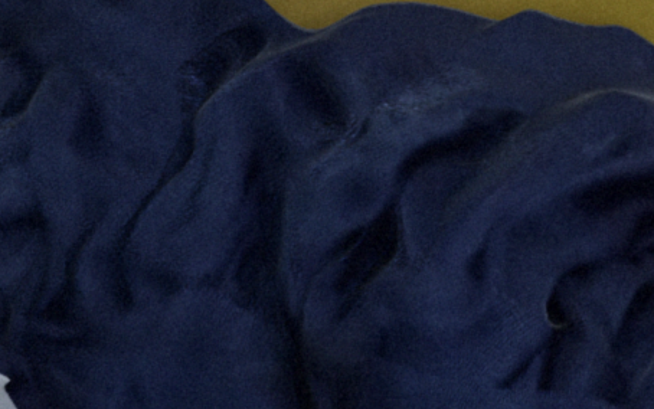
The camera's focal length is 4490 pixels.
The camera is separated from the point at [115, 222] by 8.0 feet.
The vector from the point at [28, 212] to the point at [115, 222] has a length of 0.2 feet.
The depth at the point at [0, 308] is 8.0 feet.
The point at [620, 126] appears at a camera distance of 7.8 feet.
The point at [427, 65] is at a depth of 8.1 feet.
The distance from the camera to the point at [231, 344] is 7.9 feet.
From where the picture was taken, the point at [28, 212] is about 8.0 feet away.
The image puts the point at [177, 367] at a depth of 7.9 feet.
